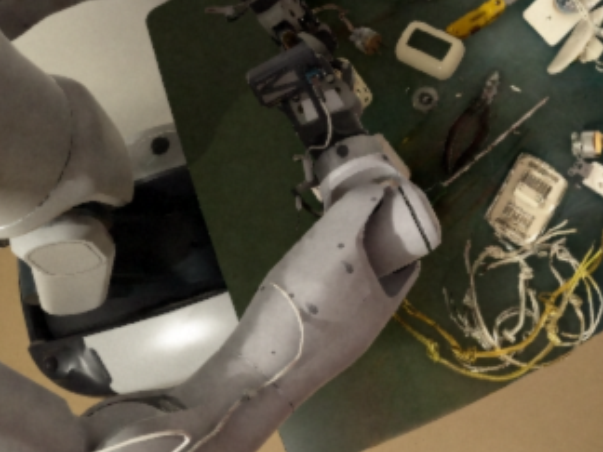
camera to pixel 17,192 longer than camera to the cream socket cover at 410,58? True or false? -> False
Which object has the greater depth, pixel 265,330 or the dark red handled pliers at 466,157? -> The dark red handled pliers at 466,157
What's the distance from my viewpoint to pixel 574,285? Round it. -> ~0.63 m
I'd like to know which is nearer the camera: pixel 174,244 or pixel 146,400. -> Pixel 146,400
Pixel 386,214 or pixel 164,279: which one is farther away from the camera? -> Pixel 164,279
